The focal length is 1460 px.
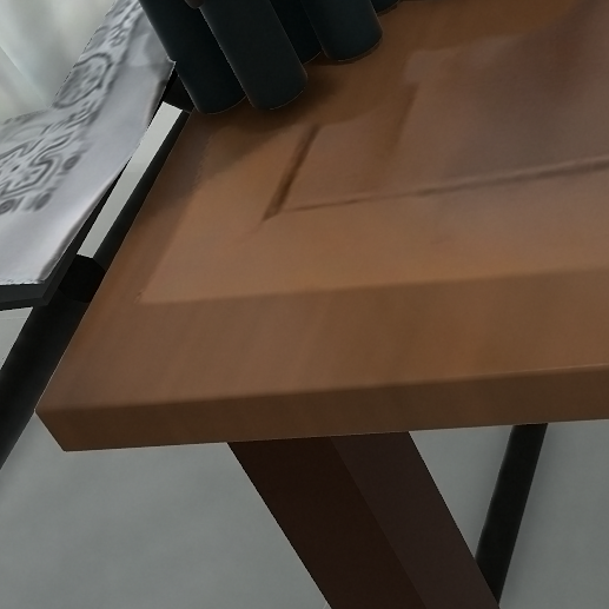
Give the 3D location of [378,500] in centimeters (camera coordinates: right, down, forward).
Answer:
(2.1, 5.6, 42.3)

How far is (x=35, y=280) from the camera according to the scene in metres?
0.362

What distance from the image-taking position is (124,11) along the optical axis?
1.565ft

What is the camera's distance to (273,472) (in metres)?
0.420

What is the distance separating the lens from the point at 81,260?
1.486 feet

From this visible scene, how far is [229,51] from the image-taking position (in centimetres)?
41.8

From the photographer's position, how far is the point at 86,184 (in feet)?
1.287

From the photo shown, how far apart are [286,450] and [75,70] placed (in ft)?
0.473

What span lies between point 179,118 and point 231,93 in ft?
1.504

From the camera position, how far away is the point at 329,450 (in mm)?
404

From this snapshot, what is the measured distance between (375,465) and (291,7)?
0.137m

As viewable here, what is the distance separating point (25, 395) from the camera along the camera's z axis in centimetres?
49.1

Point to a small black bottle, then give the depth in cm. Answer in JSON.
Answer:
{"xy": [256, 32], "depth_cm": 41.3}

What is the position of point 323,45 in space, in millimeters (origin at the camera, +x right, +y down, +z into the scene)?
(6, -77, 436)
